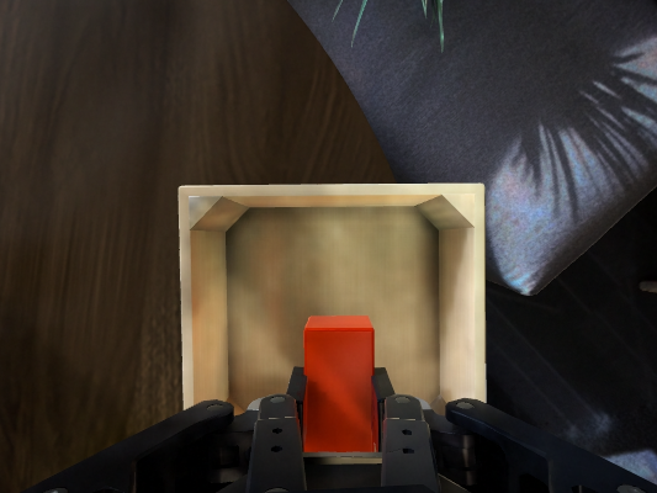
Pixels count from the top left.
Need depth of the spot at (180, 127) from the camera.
Roughly 23.3 cm.
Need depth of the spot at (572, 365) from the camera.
Roughly 128.1 cm.
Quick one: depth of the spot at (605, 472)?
Roughly 8.7 cm.
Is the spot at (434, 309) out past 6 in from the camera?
Yes.
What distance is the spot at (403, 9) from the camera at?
Roughly 86.1 cm.
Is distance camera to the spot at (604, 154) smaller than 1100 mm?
Yes.
